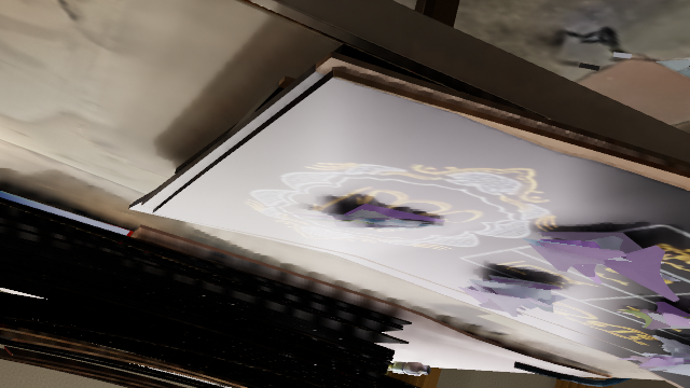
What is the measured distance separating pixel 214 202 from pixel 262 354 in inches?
17.10

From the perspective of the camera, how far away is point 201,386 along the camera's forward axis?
2.567 feet

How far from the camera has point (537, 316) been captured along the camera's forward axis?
1.713 feet

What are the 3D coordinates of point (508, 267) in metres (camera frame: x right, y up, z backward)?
(0.085, -0.039, -0.415)

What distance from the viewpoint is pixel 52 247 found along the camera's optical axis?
0.75 meters

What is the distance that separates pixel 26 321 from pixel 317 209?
43.8cm

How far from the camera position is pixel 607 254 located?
30.9 centimetres

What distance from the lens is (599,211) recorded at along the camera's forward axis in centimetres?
29.5

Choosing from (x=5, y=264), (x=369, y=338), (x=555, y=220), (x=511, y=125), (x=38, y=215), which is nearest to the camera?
(x=511, y=125)

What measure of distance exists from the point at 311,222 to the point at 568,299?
6.26 inches

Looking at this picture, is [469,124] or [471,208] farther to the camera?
[471,208]

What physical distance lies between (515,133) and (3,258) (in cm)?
63.0

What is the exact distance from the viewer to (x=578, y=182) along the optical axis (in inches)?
10.39

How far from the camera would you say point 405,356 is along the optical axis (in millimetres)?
1223

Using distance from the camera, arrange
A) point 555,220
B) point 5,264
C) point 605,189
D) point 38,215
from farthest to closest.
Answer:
point 5,264 → point 38,215 → point 555,220 → point 605,189

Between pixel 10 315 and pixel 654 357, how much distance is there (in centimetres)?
52.4

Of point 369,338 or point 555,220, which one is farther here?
point 369,338

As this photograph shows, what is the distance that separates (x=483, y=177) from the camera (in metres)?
0.27

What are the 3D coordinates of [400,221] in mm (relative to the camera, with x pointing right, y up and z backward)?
(24, -12, -341)

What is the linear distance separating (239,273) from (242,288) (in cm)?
1.7

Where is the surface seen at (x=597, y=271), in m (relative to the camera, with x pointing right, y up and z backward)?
(0.120, -0.037, -0.376)

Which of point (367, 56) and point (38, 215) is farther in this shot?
point (38, 215)

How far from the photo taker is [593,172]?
0.824 ft
